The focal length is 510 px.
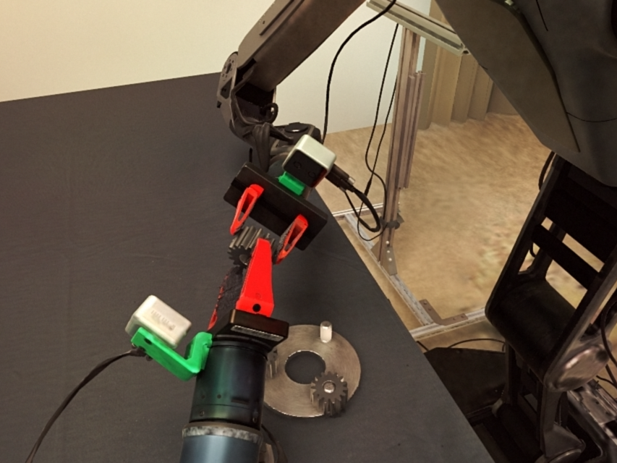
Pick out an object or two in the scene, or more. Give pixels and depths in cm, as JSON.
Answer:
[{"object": "silver gear", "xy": [335, 400], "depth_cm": 56.7}]

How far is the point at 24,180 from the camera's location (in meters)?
0.988

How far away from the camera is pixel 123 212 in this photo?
0.902 meters

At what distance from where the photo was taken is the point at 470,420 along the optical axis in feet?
4.030

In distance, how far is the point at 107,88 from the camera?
1.353 m

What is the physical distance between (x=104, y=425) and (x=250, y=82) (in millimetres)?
569

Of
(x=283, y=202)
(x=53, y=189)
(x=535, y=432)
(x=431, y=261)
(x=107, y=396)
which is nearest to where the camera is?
(x=283, y=202)

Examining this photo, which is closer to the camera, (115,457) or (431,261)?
(115,457)

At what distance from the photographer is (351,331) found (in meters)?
0.683

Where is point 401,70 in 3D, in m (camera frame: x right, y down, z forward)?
(0.273, -0.476, 1.505)

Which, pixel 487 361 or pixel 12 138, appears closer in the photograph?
pixel 12 138

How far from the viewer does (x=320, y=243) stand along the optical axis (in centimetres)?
83.1

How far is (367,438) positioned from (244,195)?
0.300m

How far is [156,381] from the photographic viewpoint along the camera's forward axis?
2.032 feet

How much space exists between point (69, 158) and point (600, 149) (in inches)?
37.99

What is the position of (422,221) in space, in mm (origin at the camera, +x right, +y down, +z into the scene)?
(528, -49, 2372)

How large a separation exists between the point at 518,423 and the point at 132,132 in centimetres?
109.2

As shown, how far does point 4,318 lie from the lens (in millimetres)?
701
